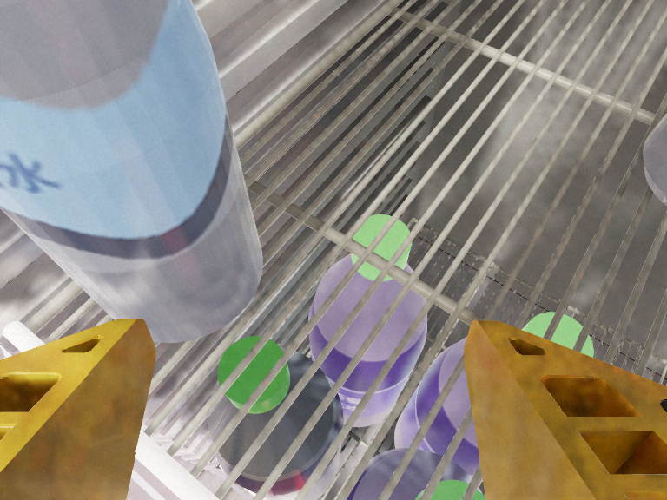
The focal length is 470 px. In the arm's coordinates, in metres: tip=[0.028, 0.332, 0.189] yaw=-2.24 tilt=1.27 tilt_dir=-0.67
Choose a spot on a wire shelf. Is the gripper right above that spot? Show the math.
Wire shelf: at (567, 83)
Where the gripper would land: (322, 459)
Offset right in the image: about 0.123 m
Offset up in the image: about 0.154 m
Image right, in the arm's axes = (cos(yaw), sin(yaw)) = (cos(-2.24), sin(-2.24)) = (-0.620, -0.784)
Image up, in the arm's axes = (-sin(yaw), cos(yaw)) = (0.784, -0.620)
Move = offset right * image right + offset up * image up = 0.123 * (-0.620, -0.784) + 0.154 * (0.784, -0.620) = (0.044, -0.192) m
Target = tip + move = (0.028, 0.332) + (0.044, -0.192) = (0.072, 0.140) m
Distance to move = sqrt(0.044^2 + (-0.192)^2) = 0.197 m
Lined up (within 0.02 m)? 0.197 >= 0.02, so no
